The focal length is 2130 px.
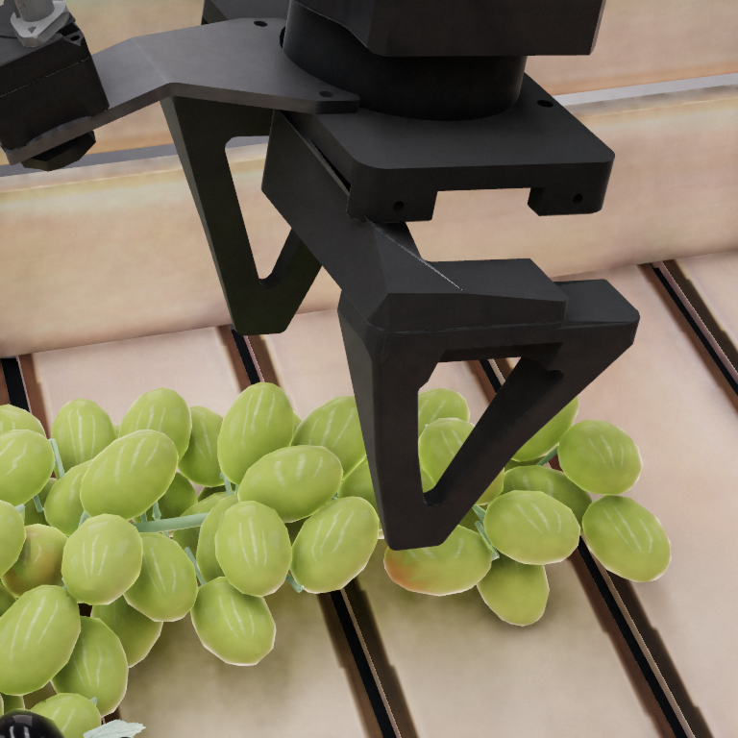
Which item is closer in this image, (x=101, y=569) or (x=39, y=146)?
(x=39, y=146)

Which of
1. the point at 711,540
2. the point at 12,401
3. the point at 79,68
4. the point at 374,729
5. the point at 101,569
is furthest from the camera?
the point at 12,401

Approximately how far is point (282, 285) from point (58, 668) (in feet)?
0.438

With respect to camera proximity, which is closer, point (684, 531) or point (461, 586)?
point (461, 586)

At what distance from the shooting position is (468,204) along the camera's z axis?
67.9 cm

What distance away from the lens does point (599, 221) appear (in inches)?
27.47

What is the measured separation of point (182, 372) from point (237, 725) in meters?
0.149

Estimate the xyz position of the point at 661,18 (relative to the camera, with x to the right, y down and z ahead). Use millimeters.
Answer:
(90, -108, 657)

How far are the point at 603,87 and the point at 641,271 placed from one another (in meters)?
0.073

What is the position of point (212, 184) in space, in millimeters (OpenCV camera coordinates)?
(-41, -48, 559)

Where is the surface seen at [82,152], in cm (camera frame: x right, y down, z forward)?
(-6.3, -4.8, 47.1)

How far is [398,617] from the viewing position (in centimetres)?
57.8

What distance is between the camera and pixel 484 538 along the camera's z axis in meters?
0.566

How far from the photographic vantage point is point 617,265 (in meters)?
0.711

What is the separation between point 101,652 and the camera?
1.679 ft

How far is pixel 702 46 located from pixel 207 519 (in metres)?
0.232

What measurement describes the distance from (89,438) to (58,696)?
8.6 centimetres

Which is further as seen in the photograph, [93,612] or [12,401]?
[12,401]

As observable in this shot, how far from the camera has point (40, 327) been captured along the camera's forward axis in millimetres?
662

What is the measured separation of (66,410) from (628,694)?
0.167m

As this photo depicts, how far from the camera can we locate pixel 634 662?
0.566 meters

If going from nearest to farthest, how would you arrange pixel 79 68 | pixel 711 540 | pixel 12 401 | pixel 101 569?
1. pixel 79 68
2. pixel 101 569
3. pixel 711 540
4. pixel 12 401

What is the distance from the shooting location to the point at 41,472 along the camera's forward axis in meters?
0.550
